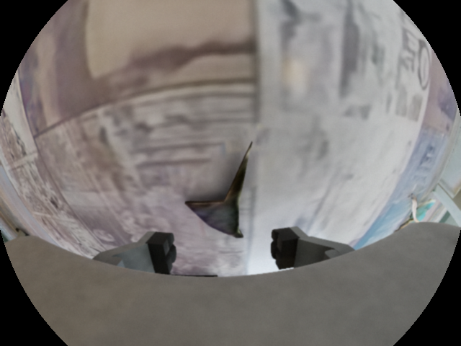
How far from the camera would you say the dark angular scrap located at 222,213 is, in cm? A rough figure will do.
10 cm.
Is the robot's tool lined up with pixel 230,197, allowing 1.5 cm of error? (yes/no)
No.
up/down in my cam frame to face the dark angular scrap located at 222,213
Up.
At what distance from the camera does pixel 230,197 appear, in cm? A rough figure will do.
9 cm.
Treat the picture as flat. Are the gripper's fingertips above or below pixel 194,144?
Below.
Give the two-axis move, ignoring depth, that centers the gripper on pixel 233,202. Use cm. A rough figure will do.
Right by 1 cm / up by 2 cm.
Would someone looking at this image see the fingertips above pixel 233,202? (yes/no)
No.
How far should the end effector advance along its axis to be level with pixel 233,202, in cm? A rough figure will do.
1 cm.
